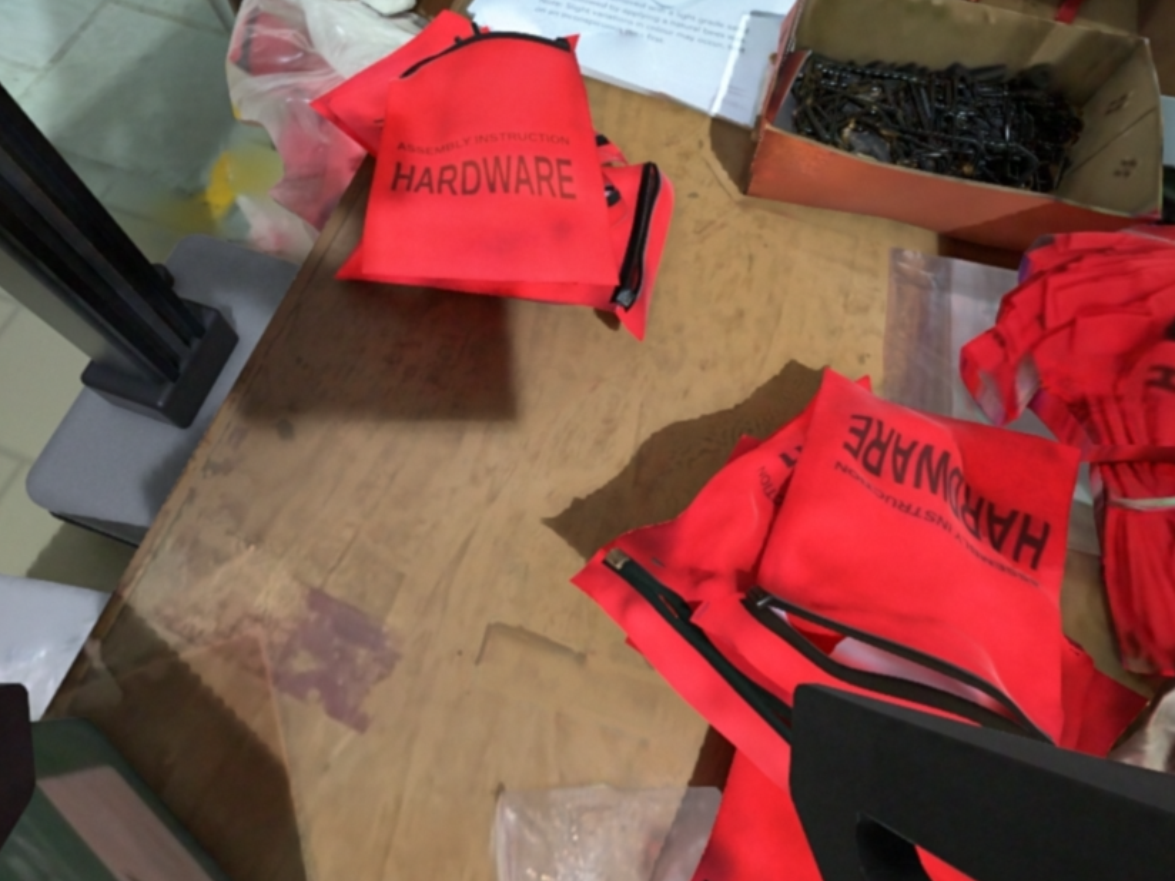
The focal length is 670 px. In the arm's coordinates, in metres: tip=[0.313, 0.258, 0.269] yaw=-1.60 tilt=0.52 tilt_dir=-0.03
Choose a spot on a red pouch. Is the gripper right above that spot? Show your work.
Red pouch: pixel (954, 498)
Where the gripper would land: (476, 694)
Gap right in the picture ≈ 0.207 m
Gap up in the picture ≈ 0.079 m
Picture right, in the arm's axes = (cos(yaw), sin(yaw)) = (cos(-1.60), sin(-1.60)) = (-0.029, -1.000)
Picture up, in the arm's axes = (-sin(yaw), cos(yaw)) = (1.000, -0.029)
Move = gap right · picture right + gap up · picture up = 0.207 · (-0.029, -1.000) + 0.079 · (1.000, -0.029) = (0.073, -0.209) m
Target = tip + move = (0.313, 0.258) + (0.073, -0.209) = (0.386, 0.049) m
Distance to move = √(0.073² + (-0.209)²) = 0.221 m
Lined up (within 0.02 m)? 0.221 ≥ 0.02, so no
